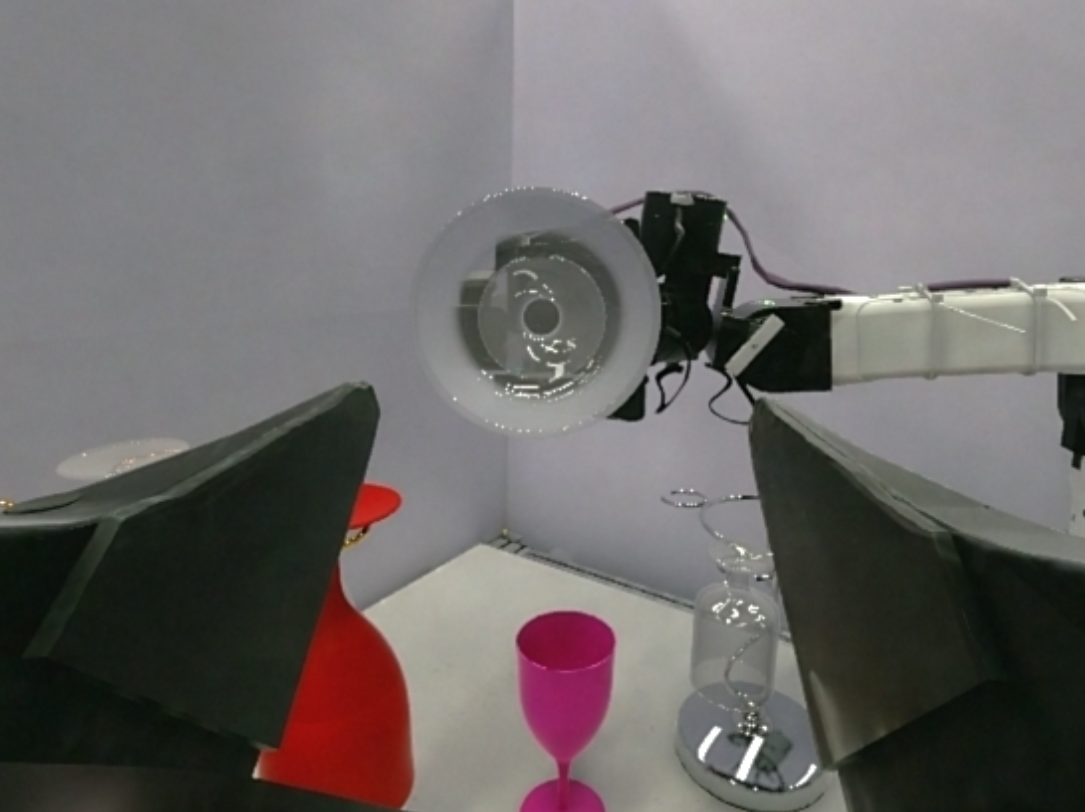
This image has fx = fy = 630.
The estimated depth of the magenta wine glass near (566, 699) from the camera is 0.490 m.
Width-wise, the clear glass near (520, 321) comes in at 0.068 m.
